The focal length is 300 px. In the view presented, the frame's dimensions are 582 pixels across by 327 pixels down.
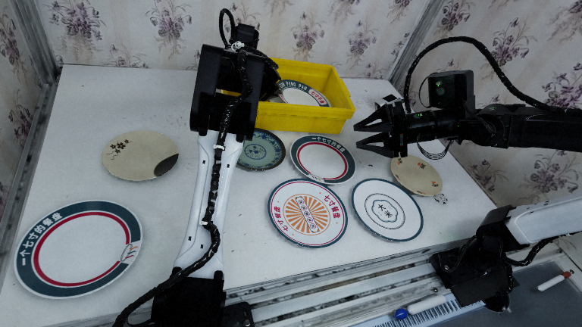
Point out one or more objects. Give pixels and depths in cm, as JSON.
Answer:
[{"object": "light yellow plate", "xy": [153, 149], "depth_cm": 71.0}, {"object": "beige plate", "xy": [402, 168], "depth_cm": 87.3}, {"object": "white plate", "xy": [389, 221], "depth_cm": 72.6}]

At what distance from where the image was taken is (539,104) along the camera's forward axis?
1.627 ft

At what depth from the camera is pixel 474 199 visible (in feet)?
2.83

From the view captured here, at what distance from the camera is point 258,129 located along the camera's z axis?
2.699ft

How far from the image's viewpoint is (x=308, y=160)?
0.80m

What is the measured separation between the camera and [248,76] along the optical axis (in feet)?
1.42

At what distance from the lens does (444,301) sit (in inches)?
23.60

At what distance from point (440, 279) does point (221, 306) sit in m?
0.49

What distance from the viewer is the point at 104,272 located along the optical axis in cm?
50.4

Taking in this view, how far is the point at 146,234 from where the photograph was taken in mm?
573

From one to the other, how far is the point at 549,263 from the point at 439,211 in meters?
0.28

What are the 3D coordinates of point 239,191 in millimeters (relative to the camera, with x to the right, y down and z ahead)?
(-117, 64, 689)

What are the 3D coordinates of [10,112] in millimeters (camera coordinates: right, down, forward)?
(-613, -112, 667)

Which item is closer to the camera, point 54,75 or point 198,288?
point 198,288

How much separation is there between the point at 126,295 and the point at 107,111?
47.9 cm

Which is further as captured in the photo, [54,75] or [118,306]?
[54,75]

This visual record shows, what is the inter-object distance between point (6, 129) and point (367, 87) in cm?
105.9

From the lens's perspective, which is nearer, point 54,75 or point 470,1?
point 54,75
